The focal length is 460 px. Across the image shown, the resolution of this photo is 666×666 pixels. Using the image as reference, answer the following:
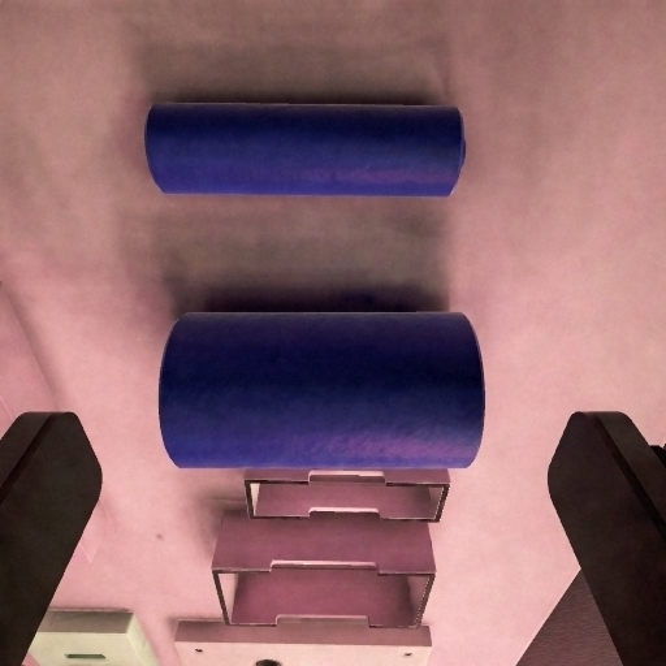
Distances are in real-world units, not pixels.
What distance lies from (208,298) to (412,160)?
5.4 centimetres

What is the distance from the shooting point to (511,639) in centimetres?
20.9

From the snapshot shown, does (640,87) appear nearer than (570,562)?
Yes

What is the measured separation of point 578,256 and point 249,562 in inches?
4.72

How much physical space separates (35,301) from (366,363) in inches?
3.01

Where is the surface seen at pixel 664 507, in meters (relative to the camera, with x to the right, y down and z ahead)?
(0.044, 0.023, 0.061)

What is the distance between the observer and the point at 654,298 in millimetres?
102

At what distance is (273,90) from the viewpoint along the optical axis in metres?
0.078

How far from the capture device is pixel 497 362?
0.113 meters

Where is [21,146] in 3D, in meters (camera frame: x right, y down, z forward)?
(-0.057, -0.034, 0.084)

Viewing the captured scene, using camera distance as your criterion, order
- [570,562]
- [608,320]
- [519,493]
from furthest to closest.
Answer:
[570,562] → [519,493] → [608,320]

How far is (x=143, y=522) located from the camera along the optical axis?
0.155m

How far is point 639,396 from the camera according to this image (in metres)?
0.120

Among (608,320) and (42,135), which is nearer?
(42,135)

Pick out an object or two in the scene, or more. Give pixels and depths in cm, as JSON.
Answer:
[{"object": "large blue cylinder", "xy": [249, 401], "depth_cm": 8.1}, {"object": "thin blue cylinder", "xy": [405, 138], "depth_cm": 7.0}]

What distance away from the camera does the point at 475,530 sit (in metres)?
0.157

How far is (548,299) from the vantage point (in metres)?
0.103

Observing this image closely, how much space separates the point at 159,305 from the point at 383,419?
0.188 feet
